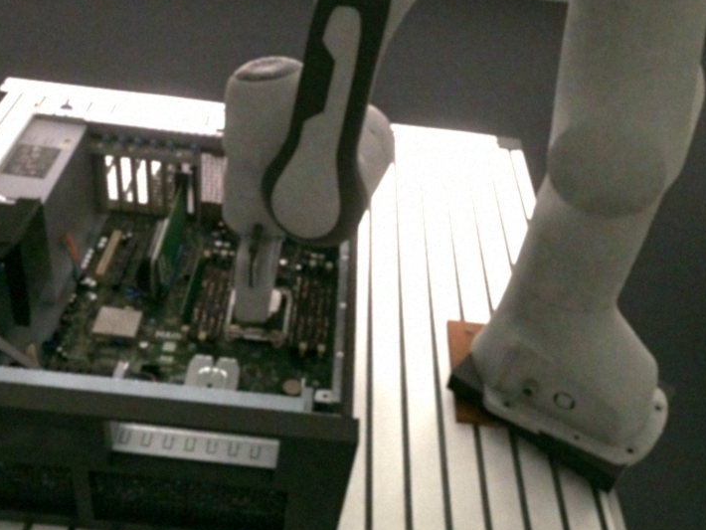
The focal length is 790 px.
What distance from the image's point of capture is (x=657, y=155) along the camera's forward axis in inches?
24.53

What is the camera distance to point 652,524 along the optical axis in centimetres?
178.6

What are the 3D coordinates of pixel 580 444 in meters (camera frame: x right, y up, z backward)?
(0.238, -0.189, -0.851)

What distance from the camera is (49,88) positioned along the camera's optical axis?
1.344m

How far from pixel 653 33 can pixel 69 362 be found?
66.2 cm

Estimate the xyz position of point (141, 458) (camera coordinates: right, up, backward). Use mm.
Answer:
(-185, -169, -688)

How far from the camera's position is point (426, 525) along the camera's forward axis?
0.798 meters

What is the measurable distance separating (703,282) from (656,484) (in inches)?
33.35

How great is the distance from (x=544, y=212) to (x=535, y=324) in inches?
4.86

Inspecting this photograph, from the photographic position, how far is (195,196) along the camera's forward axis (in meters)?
1.052

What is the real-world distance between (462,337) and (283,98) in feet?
1.314

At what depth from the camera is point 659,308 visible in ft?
7.736

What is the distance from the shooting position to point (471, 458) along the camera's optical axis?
86.8 centimetres

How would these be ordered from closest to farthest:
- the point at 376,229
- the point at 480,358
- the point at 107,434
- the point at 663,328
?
the point at 107,434 → the point at 480,358 → the point at 376,229 → the point at 663,328

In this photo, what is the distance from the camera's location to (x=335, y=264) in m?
1.050

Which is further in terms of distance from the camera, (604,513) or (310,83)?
(604,513)

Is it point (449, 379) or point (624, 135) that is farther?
point (449, 379)

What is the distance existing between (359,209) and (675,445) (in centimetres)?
155.7

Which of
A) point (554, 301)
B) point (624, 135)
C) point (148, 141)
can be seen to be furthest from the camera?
point (148, 141)

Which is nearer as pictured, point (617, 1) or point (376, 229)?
point (617, 1)

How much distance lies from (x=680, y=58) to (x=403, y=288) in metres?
0.513

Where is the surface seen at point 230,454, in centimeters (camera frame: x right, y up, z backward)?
(-10.9, -16.8, -70.4)

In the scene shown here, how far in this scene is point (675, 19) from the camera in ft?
2.039
